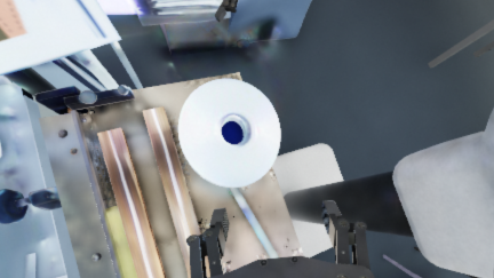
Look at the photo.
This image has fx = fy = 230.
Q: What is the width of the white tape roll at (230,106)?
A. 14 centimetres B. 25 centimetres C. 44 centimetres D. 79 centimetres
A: A. 14 centimetres
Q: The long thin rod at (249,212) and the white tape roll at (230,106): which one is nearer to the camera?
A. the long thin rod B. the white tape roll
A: B. the white tape roll
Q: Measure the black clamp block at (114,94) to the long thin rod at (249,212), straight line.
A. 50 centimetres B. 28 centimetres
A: B. 28 centimetres
